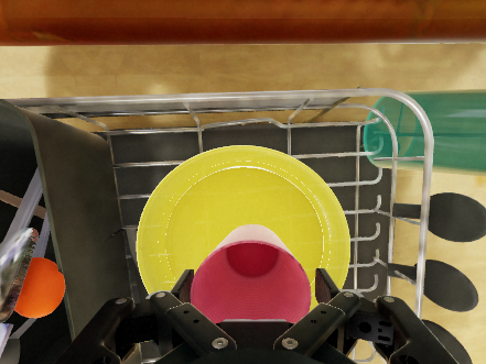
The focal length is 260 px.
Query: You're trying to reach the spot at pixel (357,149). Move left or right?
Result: right
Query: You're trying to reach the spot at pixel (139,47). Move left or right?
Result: left
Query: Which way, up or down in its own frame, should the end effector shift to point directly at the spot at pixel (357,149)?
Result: up
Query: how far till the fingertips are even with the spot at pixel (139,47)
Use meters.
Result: 0.118 metres
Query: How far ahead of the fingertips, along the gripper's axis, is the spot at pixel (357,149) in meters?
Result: 0.095 metres
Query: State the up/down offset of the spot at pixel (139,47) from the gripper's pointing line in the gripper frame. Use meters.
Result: up 0.205 metres
